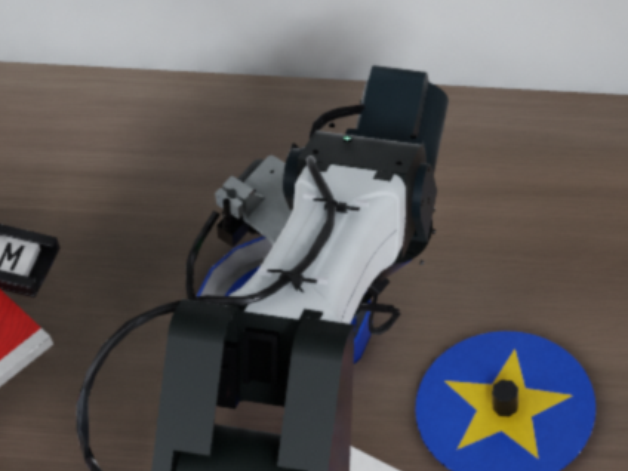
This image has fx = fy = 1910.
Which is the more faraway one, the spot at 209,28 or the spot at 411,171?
The spot at 209,28 is deeper.
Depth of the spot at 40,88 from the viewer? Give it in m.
Around 1.59 meters.
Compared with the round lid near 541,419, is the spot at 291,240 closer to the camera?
Yes
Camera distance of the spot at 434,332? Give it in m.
It's 1.41 meters away.
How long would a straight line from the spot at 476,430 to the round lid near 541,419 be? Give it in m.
It's about 0.05 meters.
